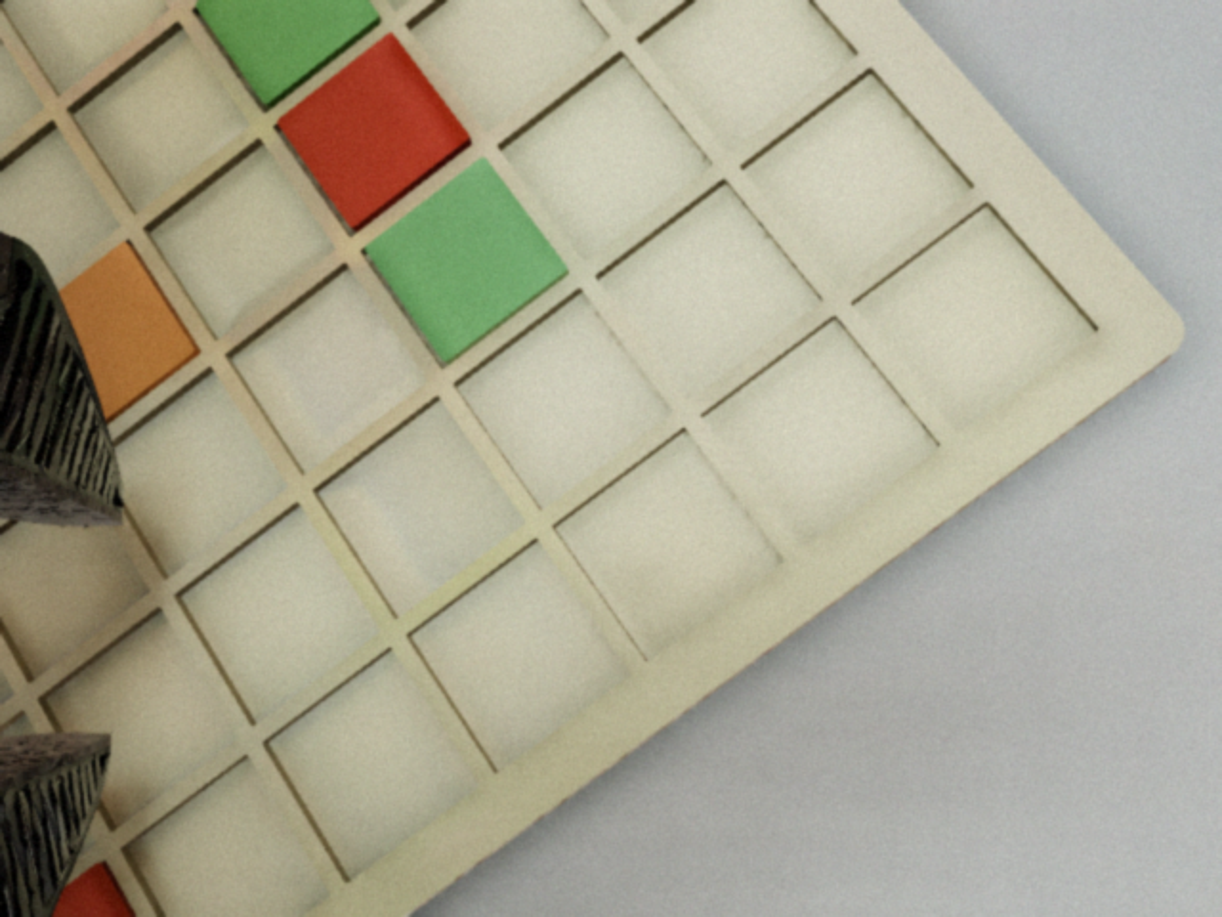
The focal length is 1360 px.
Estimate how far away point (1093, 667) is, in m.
0.20
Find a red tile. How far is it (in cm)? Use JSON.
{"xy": [384, 153], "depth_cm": 22.9}
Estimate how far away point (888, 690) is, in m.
0.20
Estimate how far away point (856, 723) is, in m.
0.20
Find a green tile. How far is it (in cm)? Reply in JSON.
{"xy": [472, 251], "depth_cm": 22.2}
